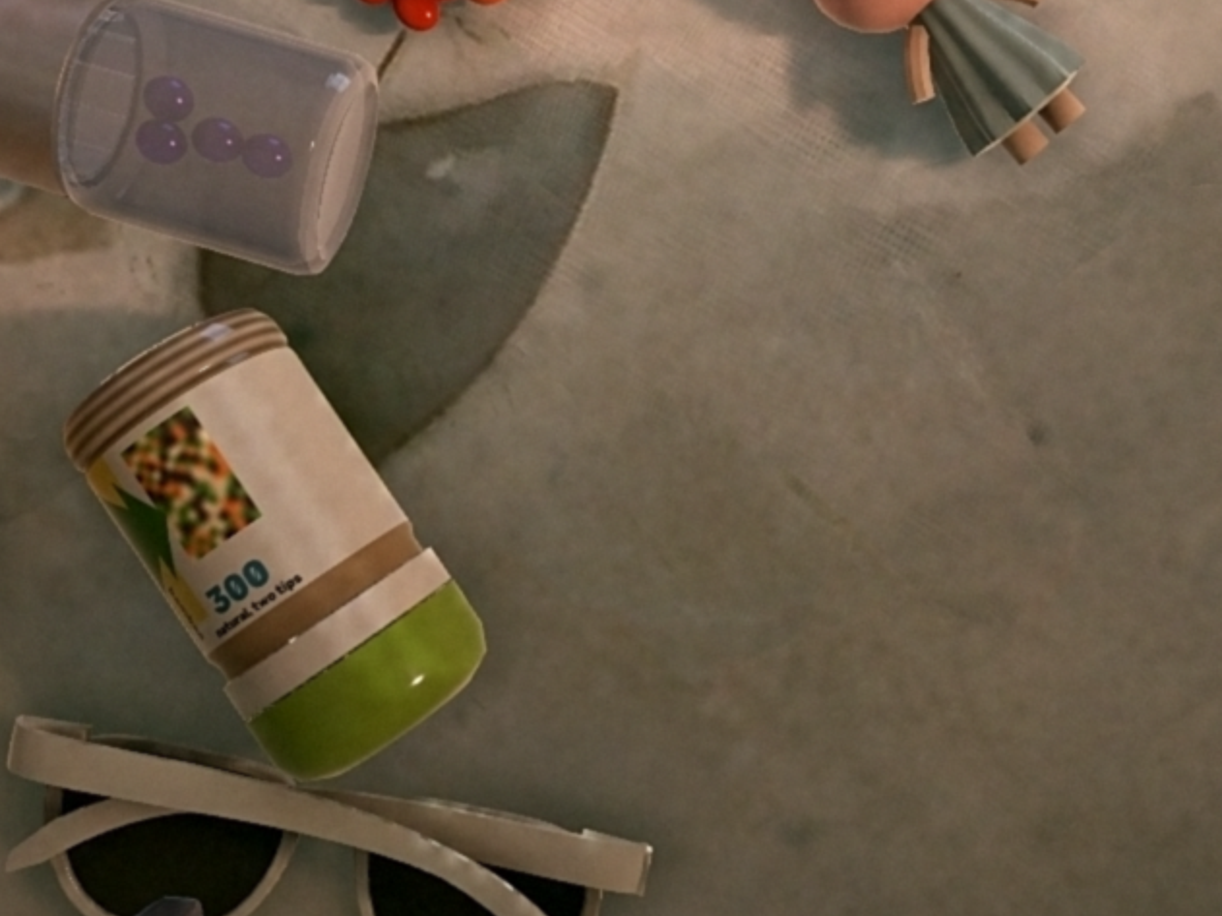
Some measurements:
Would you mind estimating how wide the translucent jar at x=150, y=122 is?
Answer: 4.0 cm
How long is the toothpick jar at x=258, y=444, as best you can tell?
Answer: 6.0 cm
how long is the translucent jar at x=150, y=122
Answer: 5.8 cm
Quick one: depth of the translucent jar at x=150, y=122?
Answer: 23.6 cm
